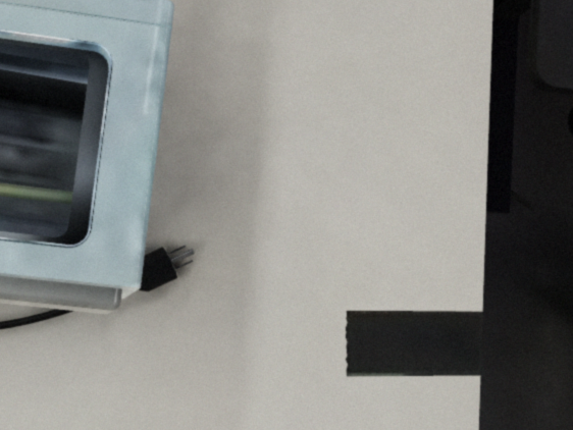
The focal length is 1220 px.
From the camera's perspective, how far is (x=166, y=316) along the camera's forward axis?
93.7cm

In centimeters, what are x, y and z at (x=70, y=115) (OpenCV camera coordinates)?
(-14.9, -6.9, 84.2)

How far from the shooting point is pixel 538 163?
1.80 m

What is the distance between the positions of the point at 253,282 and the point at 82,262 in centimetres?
24.7

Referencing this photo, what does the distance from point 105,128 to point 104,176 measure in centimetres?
2.9

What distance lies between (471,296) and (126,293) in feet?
0.99

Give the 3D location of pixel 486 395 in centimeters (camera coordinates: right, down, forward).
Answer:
(28.5, 25.7, 175.3)

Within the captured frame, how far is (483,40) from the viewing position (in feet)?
3.32

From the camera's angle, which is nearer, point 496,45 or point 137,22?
point 137,22

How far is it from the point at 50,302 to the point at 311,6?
359mm

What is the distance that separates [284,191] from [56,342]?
0.696ft

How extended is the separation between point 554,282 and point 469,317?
2.761 feet

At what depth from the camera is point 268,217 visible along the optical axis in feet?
3.15

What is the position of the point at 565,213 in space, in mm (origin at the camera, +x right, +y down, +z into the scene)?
(408, -2, 1804)

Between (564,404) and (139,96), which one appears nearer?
(139,96)

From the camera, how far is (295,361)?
0.95 m

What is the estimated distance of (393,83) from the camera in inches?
39.06

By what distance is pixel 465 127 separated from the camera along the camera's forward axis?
1000 millimetres

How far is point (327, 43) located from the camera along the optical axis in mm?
985

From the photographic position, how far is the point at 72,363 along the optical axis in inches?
36.21
